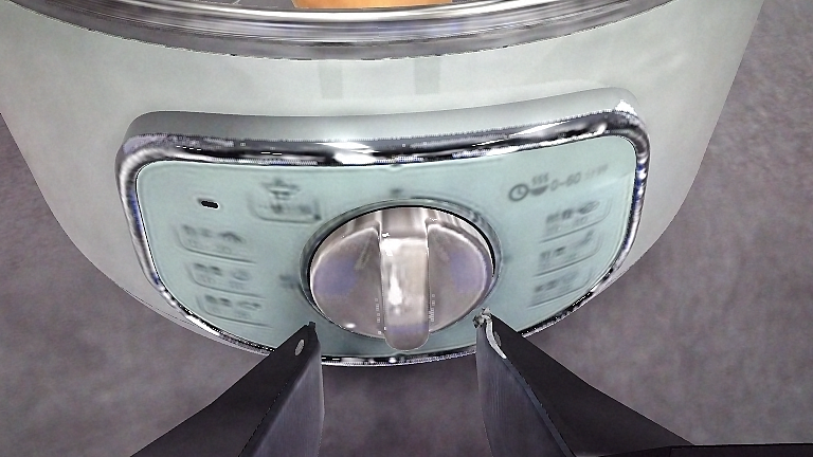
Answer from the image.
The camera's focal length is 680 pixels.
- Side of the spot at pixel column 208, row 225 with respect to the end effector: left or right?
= left
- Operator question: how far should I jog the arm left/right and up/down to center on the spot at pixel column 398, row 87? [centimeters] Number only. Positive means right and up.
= (+0.0, +4.9)
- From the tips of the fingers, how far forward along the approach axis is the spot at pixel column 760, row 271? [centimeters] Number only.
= 10.5
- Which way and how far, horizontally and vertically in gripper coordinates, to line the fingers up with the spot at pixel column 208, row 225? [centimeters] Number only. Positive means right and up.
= (-3.9, +1.9)
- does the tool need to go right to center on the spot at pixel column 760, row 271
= Yes
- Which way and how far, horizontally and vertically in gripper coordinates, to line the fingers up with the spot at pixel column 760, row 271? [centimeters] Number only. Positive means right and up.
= (+13.6, -3.8)
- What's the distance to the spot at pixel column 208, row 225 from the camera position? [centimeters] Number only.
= 14.0
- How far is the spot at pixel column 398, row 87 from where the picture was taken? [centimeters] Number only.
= 12.1
